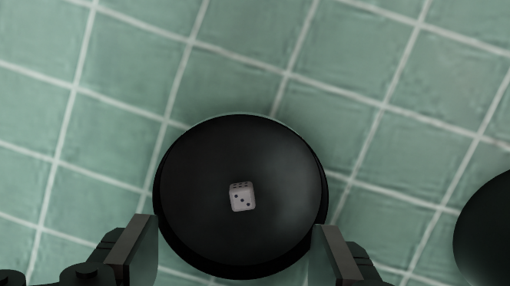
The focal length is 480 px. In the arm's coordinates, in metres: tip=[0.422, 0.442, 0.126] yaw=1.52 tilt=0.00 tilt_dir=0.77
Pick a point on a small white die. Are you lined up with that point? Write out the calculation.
Small white die: pixel (241, 202)
Where the gripper would land: (237, 170)
Offset right in the picture ≈ 0.003 m
Offset up in the picture ≈ -0.012 m
Picture right, in the arm's axes = (cos(yaw), sin(yaw)) = (cos(1.52), sin(1.52)) = (0.051, 0.999)
Picture up, in the arm's axes = (-sin(yaw), cos(yaw)) = (-0.999, 0.051)
Move = offset right · picture right + offset up · picture up = 0.003 · (0.051, 0.999) + (-0.012) · (-0.999, 0.051) = (0.012, 0.002) m
Goal = tip + move = (0.422, 0.442) + (0.012, 0.002) = (0.434, 0.444) m
Length of the move = √(0.012² + 0.002²) = 0.012 m
Lined up (within 0.02 m)? 0.012 < 0.02, so yes
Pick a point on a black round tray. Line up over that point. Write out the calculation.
Black round tray: pixel (210, 234)
Where the gripper would land: (237, 170)
Offset right in the picture ≈ -0.011 m
Offset up in the picture ≈ -0.035 m
Picture right, in the arm's axes = (cos(yaw), sin(yaw)) = (cos(1.52), sin(1.52)) = (0.051, 0.999)
Picture up, in the arm's axes = (-sin(yaw), cos(yaw)) = (-0.999, 0.051)
Move = offset right · picture right + offset up · picture up = -0.011 · (0.051, 0.999) + (-0.035) · (-0.999, 0.051) = (0.034, -0.013) m
Goal = tip + move = (0.422, 0.442) + (0.034, -0.013) = (0.456, 0.429) m
Length of the move = √(0.034² + (-0.013)²) = 0.036 m
Lined up before the move (within 0.02 m)? 0.036 ≥ 0.02, so no
